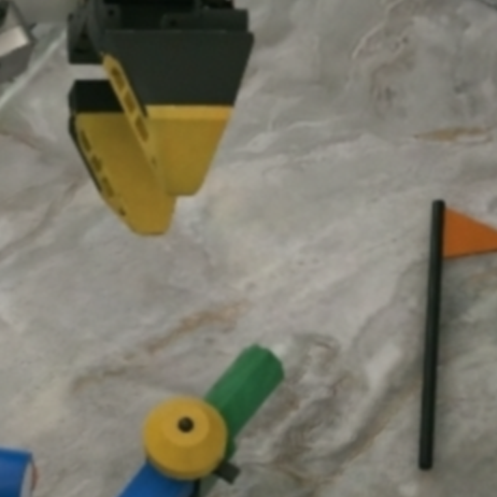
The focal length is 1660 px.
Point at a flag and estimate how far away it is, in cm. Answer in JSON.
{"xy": [480, 237], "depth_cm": 105.0}
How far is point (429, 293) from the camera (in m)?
1.024
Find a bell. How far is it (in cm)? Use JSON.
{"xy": [188, 452], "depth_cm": 70.6}
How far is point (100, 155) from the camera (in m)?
0.735
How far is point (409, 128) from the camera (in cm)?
110.6
